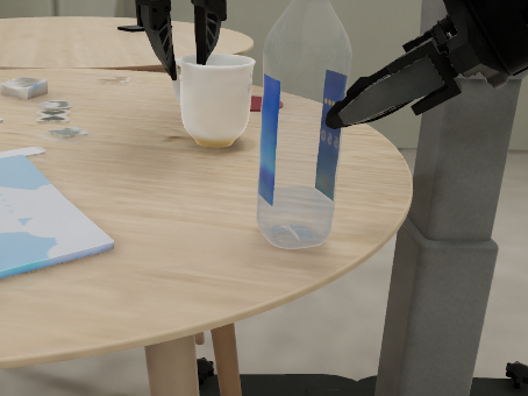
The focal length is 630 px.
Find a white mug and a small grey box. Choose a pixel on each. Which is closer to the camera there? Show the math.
White mug: at (214, 87), depth ≈ 73.6 cm
Small grey box: at (25, 85), depth ≈ 101.4 cm
Compare the depths: 73.6 < 101.4
Closer: white mug
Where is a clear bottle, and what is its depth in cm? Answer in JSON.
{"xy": [309, 160], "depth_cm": 49.2}
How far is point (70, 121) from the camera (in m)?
0.89
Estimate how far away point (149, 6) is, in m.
0.69
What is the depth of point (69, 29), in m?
1.82
